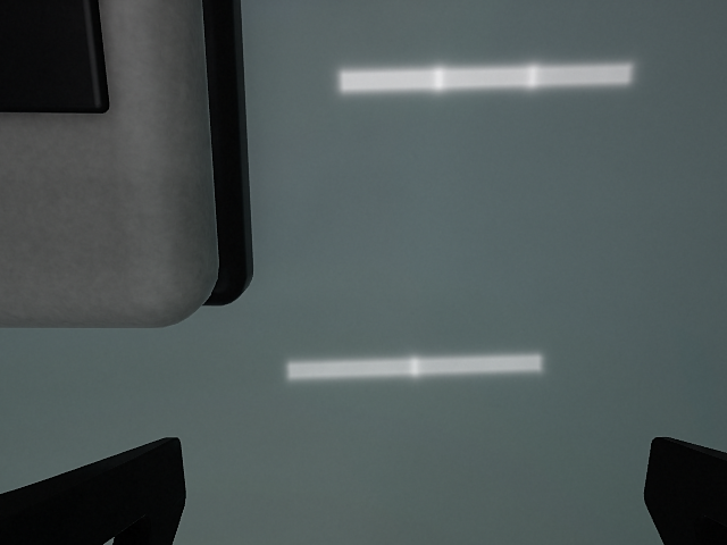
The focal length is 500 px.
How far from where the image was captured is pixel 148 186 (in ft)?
0.964

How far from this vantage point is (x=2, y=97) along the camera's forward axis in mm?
271

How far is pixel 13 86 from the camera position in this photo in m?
0.270

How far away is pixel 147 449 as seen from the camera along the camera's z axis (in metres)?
0.084

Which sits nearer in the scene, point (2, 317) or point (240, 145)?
point (2, 317)

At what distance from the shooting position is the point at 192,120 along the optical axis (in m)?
0.307

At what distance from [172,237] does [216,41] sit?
15.0cm

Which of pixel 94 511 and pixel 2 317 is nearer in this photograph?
pixel 94 511

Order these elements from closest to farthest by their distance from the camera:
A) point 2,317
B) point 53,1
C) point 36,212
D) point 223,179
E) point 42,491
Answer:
point 42,491 < point 53,1 < point 36,212 < point 2,317 < point 223,179

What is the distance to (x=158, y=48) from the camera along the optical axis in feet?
0.926

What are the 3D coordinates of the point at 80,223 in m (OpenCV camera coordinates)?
(-0.164, -0.029, 0.294)

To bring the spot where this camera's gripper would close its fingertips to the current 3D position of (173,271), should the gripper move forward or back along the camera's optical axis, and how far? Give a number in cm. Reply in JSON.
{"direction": "forward", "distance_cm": 21.4}

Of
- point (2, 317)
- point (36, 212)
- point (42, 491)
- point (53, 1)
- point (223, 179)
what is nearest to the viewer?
point (42, 491)

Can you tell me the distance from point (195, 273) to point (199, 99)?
0.108m

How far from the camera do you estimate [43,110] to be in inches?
10.82

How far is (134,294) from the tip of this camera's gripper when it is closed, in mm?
257

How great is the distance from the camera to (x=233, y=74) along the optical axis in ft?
1.217

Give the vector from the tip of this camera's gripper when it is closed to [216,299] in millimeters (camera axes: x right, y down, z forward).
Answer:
(-126, -17, 302)

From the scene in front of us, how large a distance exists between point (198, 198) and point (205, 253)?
0.036 meters

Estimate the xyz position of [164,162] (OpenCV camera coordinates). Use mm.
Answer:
(-116, -64, 296)

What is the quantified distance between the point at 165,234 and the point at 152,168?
0.128ft

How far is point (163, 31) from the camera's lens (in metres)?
0.282

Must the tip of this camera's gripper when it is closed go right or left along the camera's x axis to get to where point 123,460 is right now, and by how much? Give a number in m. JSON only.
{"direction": "left", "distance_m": 0.046}

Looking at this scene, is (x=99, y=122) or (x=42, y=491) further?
(x=99, y=122)

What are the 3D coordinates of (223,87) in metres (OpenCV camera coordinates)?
(-0.101, -0.133, 0.365)

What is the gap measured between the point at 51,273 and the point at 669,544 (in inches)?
12.74

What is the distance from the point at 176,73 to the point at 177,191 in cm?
6.7
